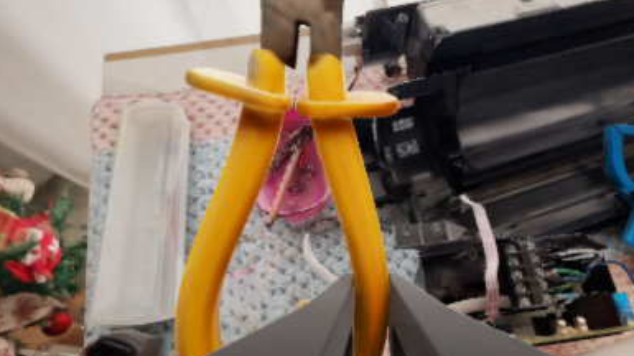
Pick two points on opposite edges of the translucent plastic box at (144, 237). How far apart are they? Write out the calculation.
Actual size ≈ 20.8 cm
Edges: (131, 324), (167, 102)
Size in pixels = √((167 − 131)² + (324 − 102)²) = 225 px
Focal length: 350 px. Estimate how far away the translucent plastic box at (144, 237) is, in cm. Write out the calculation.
Depth = focal length × actual size ÷ size in pixels = 350 × 20.8 ÷ 225 = 32.4 cm
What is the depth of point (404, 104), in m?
0.437
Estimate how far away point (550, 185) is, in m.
0.402
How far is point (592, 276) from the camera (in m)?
0.321
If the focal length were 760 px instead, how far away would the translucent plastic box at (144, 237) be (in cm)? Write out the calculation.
Depth = focal length × actual size ÷ size in pixels = 760 × 20.8 ÷ 225 = 70.3 cm
